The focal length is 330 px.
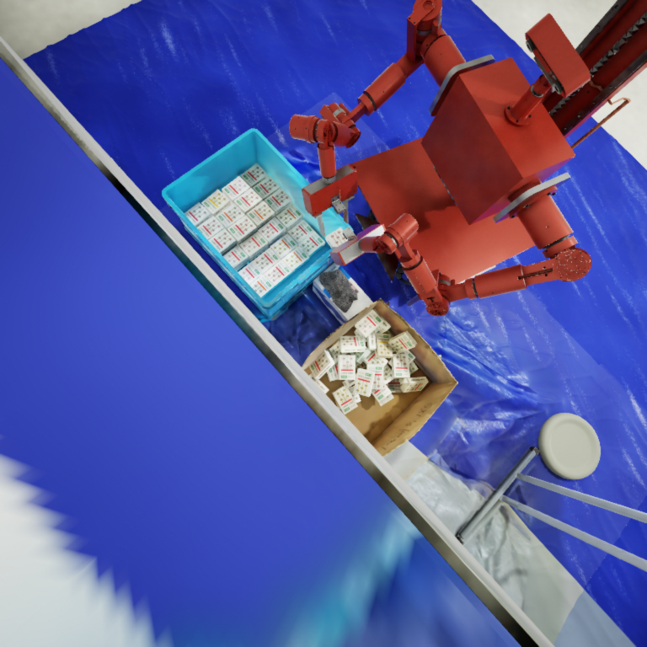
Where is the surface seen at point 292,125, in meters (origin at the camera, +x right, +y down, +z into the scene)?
(-0.076, -0.491, 0.811)

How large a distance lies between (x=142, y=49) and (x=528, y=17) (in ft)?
6.773

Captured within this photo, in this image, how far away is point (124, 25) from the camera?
1.494 metres

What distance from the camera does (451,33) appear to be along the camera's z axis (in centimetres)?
173.7

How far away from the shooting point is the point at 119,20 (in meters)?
1.501

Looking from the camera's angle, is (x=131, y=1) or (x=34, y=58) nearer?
(x=34, y=58)

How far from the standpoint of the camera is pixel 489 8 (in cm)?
181.2

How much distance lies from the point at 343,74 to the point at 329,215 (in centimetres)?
89.8

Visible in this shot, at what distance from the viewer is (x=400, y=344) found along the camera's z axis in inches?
48.72

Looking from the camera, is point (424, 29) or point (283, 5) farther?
point (283, 5)

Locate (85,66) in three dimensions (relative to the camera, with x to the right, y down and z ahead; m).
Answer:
(-1.046, -1.127, 1.432)

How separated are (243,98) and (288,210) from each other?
617mm

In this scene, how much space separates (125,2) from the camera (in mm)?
1524

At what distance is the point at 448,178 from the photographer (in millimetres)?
969

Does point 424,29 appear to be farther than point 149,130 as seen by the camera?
No

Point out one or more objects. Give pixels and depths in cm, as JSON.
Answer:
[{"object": "blue plastic crate", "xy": [279, 168], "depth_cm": 126.3}, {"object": "small carton", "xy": [362, 377], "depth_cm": 121.1}]

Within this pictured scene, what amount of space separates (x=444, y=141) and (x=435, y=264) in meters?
0.389

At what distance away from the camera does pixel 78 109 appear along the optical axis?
54.71 inches
